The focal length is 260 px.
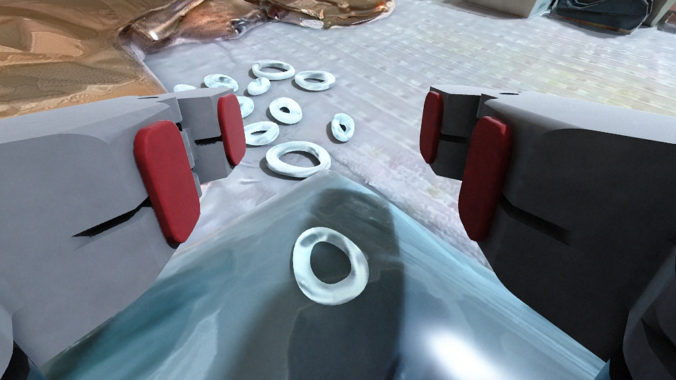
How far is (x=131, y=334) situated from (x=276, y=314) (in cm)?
5.5

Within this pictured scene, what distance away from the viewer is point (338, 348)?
9.6 cm

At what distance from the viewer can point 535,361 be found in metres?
0.102

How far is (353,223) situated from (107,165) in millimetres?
113

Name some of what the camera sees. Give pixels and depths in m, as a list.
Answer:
- thick white ring [335, 119]: 0.233 m

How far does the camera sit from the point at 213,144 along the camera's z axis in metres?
0.107

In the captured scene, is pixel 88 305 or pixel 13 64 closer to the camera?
pixel 88 305

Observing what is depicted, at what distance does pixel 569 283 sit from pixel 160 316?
13.3cm

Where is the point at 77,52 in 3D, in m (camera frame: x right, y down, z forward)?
(-0.267, -0.141, 0.266)

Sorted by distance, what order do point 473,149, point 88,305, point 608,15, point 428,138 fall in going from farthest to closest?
point 608,15 > point 428,138 > point 473,149 > point 88,305

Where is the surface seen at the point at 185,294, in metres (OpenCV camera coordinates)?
(-0.067, 0.046, 0.114)

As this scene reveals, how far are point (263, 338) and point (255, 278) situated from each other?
1.07 inches

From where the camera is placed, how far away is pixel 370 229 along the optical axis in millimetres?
144

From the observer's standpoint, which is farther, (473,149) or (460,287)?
(460,287)

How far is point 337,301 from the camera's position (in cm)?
10.7

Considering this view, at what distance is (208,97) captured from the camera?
100mm

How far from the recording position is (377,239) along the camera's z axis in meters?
0.139

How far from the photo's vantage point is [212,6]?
369 mm
